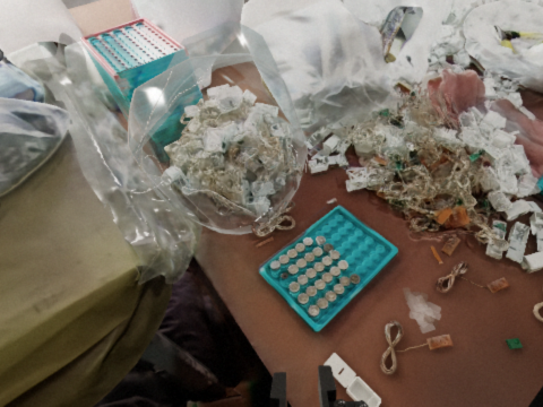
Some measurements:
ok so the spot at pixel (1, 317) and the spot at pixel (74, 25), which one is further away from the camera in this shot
spot at pixel (74, 25)

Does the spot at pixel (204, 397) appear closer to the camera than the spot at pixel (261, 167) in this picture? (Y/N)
N.

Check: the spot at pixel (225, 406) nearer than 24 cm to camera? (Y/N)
N.

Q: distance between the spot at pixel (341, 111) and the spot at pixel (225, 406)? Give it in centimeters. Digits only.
48.6

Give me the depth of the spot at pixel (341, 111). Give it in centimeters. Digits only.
42.5

